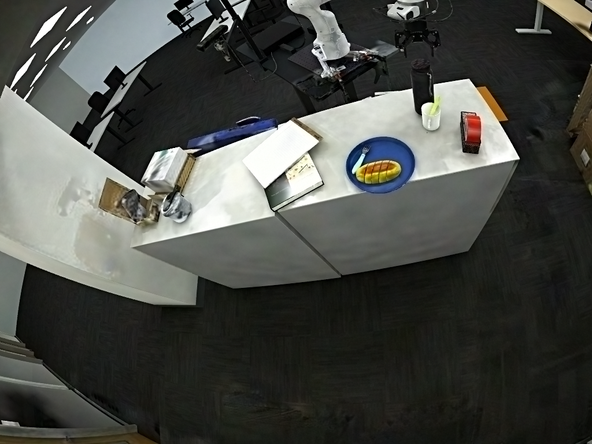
What's the 3D distance the blue plate located at (399, 156) to pixel (274, 265) in meters? 0.96 metres
From where this photo was taken, how far away is the cardboard box located at (113, 204) in meters? 1.16 metres
Estimate the extra distance from the camera to pixel (274, 265) compared with the book located at (300, 170). Report lengths in meters. 0.56 metres
Between the white box located at (173, 164) and pixel (260, 327), which is nearer the lens? the white box located at (173, 164)
Relative to the camera, is the blue plate located at (399, 156) nearer than pixel (432, 291)? yep
Report the depth value at pixel (274, 347). Report lengths in meters. 1.82 metres
What's the depth of pixel (199, 198) in this frame in meters? 1.19 metres
